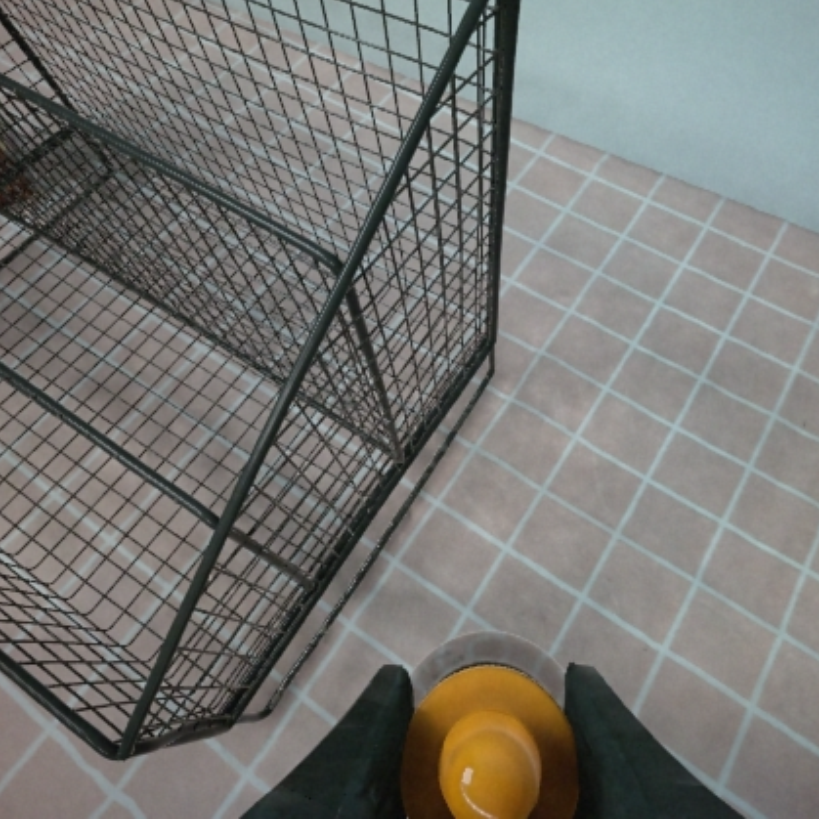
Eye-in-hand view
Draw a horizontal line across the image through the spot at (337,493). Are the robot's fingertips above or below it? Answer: Below
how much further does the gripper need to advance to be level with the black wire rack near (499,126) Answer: About 10.0 cm
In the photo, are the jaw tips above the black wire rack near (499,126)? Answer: No
